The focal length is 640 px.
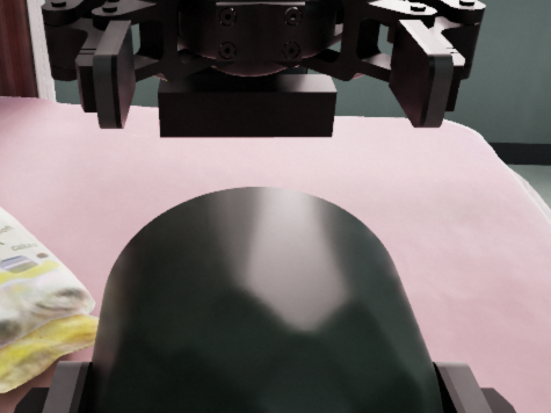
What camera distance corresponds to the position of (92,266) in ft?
1.662

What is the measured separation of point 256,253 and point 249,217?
0.044ft

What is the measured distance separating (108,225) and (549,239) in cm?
39.0

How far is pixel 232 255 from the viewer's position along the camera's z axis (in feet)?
0.405

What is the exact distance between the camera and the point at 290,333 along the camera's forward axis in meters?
0.107

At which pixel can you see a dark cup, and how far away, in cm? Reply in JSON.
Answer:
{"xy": [245, 342], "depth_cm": 10.6}

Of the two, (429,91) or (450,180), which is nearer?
(429,91)

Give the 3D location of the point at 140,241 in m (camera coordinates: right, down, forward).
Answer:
(-0.031, 0.008, 0.144)

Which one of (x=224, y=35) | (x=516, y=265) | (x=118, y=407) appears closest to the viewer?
(x=118, y=407)

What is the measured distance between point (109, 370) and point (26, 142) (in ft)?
2.083

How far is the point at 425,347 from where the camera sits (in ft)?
0.427

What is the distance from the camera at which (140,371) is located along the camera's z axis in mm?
109

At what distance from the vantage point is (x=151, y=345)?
0.111 metres

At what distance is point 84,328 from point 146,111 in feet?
1.407

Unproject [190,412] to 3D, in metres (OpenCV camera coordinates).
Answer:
(-0.014, 0.033, 0.101)

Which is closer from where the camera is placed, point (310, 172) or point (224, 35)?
point (224, 35)

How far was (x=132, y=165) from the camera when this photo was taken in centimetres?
66.4

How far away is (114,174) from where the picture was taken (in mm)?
643
